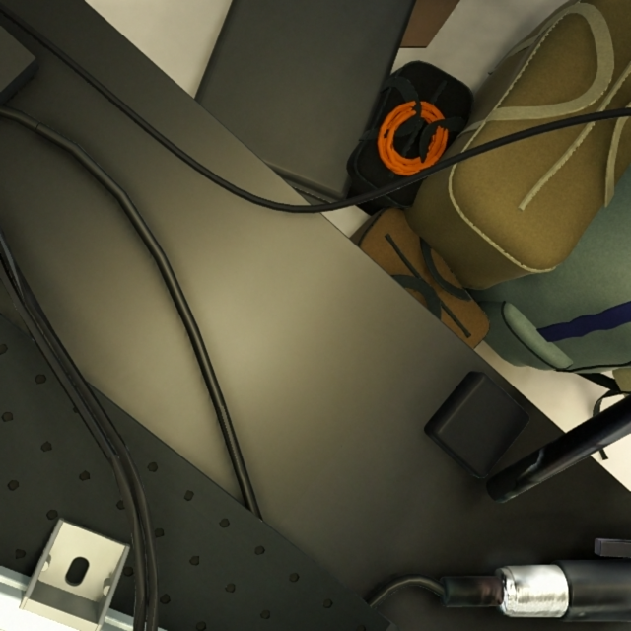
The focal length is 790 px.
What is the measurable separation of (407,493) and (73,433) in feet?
0.65

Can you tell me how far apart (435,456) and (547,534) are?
9.1 centimetres

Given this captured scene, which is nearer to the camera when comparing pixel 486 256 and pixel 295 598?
pixel 295 598

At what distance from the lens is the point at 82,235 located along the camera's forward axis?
437mm

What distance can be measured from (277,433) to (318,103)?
761 millimetres

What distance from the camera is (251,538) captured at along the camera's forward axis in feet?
1.44

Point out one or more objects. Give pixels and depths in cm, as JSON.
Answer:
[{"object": "black cylinder", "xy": [592, 592], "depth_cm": 46.1}]

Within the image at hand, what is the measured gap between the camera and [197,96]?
108.5 centimetres

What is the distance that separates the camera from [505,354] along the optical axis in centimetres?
125.4

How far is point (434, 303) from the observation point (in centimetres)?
112.9

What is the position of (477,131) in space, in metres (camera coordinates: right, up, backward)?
(0.207, 0.235, -1.004)

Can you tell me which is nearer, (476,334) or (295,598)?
(295,598)

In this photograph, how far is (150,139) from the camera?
448 mm

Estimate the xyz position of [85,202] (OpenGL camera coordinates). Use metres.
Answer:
(-0.128, 0.063, -0.438)

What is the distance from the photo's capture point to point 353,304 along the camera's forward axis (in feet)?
1.55

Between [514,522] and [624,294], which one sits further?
[624,294]

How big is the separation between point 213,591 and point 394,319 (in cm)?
18.7

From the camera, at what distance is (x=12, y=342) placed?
1.362ft
